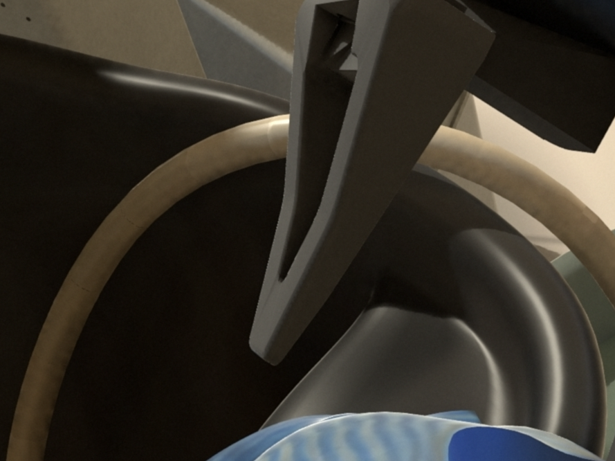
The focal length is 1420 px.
**If you measured from the camera, how much farther would the beige hose located at column 31, row 410 be than point column 297, row 239?
1) 262 millimetres
2) 172 millimetres**
1)

**What depth does the camera see point column 41, row 455 at?
1) 561 millimetres
2) 293 millimetres**
1)

**Along the viewing direction, how far away is point column 533, row 415?
1) 575 millimetres
2) 394 millimetres**
2)

**Range to point column 438, row 119?
1) 259 millimetres
2) 401 millimetres**
1)

**What's the distance to point column 244, row 342 from the camera position?
1) 558 millimetres
2) 941 millimetres**
1)

